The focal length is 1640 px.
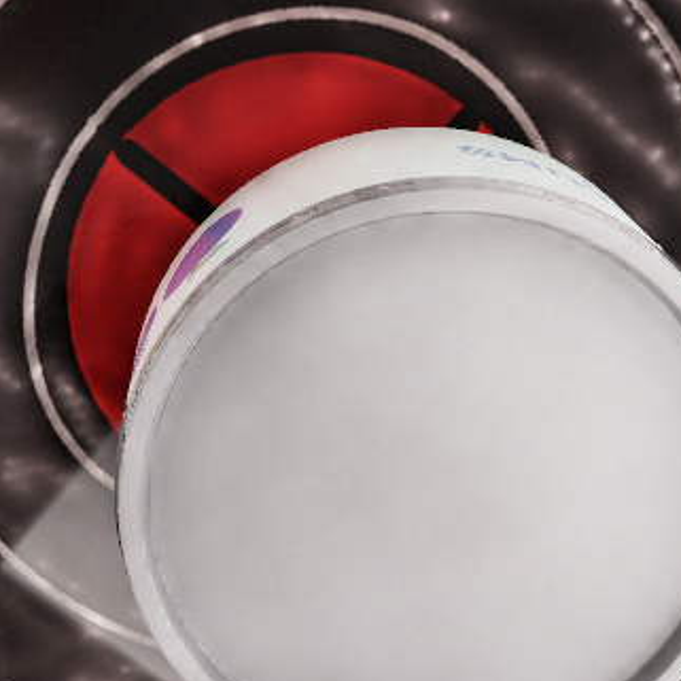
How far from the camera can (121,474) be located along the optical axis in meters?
0.15

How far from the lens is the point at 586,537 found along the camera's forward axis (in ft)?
0.53

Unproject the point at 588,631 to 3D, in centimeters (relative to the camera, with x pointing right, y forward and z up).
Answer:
(2.5, 16.6, -3.0)

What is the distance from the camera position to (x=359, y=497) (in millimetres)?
160

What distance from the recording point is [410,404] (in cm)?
15.8

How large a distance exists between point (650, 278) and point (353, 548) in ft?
0.13

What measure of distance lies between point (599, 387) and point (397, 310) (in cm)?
2.1

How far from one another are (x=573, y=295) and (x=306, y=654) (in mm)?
45

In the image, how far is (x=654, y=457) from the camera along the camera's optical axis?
16.1 cm

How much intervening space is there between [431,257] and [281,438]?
0.02m

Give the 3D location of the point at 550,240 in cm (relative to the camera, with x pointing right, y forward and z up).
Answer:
(2.0, 15.4, 0.9)

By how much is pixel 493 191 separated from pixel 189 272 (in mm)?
32

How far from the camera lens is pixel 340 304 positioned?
15.4 centimetres

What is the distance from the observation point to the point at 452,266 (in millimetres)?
154

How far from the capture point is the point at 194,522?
0.16m

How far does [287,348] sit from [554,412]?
0.088 ft

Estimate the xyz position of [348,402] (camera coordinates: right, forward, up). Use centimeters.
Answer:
(0.1, 15.7, -0.6)

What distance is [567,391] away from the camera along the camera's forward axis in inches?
6.23
